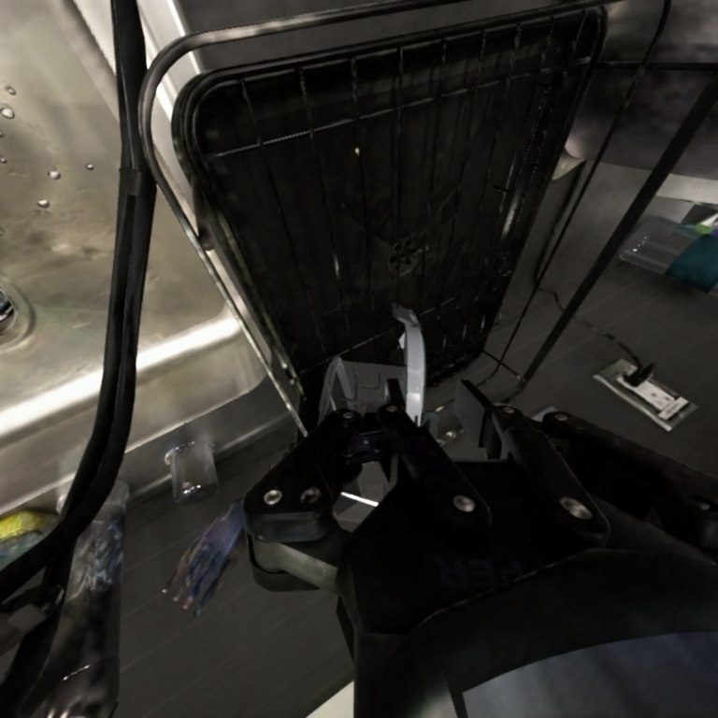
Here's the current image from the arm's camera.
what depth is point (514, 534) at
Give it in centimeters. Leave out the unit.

7

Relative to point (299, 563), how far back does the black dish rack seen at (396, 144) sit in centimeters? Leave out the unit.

12

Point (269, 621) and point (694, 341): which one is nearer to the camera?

point (269, 621)

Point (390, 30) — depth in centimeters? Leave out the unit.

17

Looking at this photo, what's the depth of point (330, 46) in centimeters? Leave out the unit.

17

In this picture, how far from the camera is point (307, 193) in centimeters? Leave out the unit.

18

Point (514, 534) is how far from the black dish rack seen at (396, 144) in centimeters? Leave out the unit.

22

